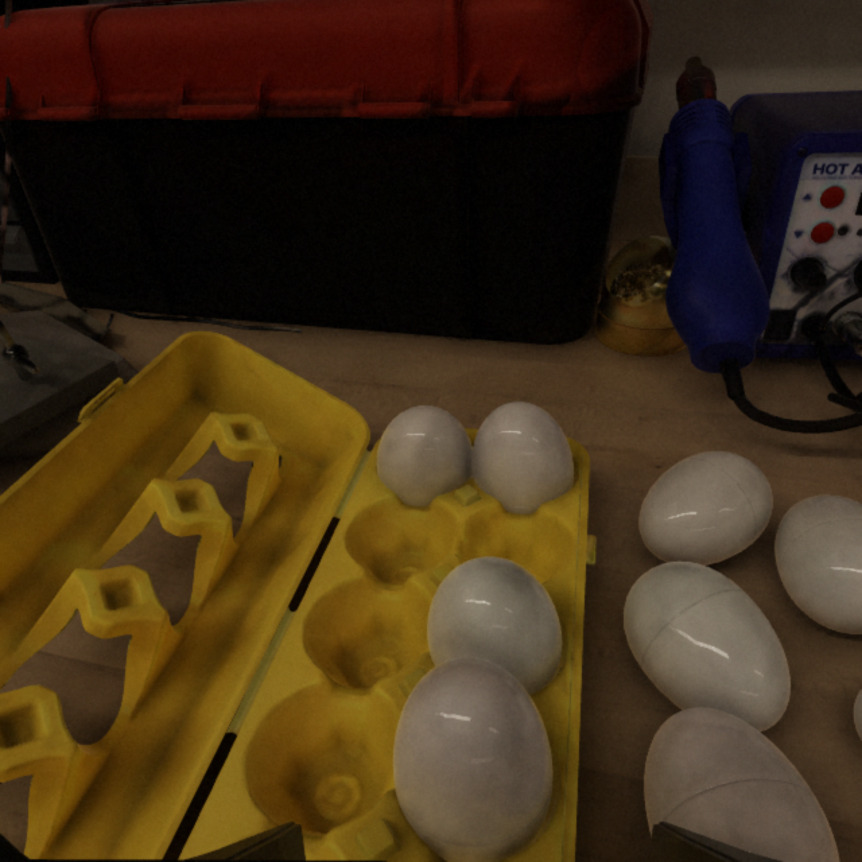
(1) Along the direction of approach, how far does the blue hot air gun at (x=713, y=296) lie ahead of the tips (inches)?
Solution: Approx. 9.9 inches
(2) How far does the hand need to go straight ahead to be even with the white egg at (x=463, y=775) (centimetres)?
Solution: Approx. 2.4 centimetres
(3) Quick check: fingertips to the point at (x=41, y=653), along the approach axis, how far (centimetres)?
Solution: Approx. 11.6 centimetres
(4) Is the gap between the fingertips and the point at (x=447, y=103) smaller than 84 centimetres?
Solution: Yes
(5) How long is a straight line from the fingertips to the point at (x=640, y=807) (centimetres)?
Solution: Approx. 9.5 centimetres
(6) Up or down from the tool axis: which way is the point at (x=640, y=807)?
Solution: Down
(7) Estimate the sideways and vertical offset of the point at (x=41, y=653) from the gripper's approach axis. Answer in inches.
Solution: Left 6.8 inches; down 1.8 inches
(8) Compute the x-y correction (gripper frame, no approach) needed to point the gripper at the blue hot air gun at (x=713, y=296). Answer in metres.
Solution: Right 0.129 metres; up 0.081 metres
